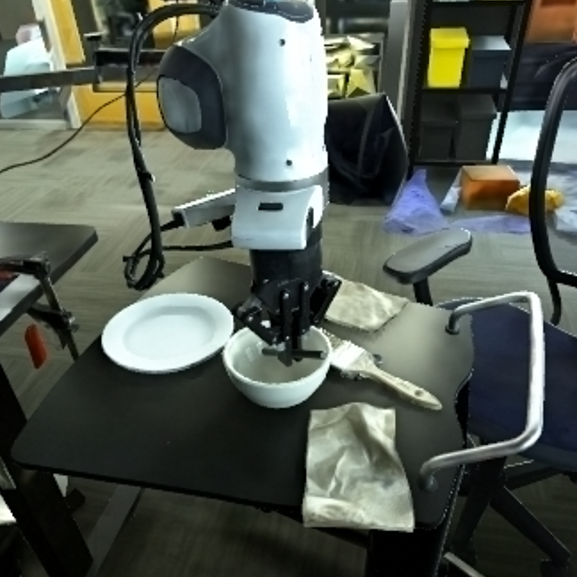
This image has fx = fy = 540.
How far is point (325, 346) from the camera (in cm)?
66.2
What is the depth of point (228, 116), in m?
0.461
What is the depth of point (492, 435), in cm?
93.7
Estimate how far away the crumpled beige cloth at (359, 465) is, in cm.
57.9
